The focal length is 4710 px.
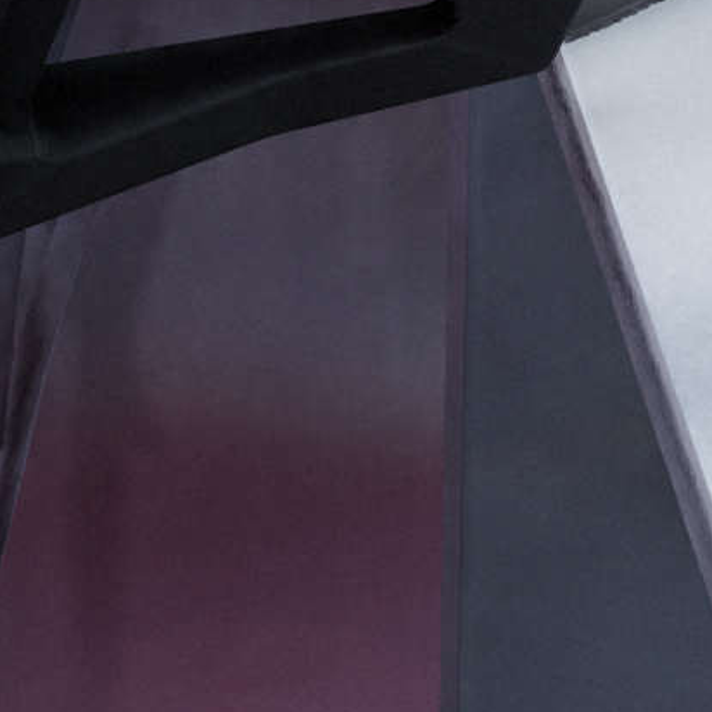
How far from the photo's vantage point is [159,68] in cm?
50.9

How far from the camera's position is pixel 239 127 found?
20.08 inches

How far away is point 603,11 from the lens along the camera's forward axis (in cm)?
54.3

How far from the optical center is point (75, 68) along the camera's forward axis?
0.509 metres

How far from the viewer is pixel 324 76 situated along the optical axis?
1.673 ft

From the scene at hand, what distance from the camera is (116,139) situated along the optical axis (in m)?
0.501

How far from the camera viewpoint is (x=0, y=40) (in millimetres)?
490

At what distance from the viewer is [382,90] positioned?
1.688ft

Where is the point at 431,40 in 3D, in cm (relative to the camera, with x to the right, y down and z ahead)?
(0.8, -3.4, 51.2)

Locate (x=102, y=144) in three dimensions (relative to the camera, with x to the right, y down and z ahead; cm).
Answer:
(-2.7, -2.2, 50.1)

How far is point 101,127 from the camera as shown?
50.2 cm
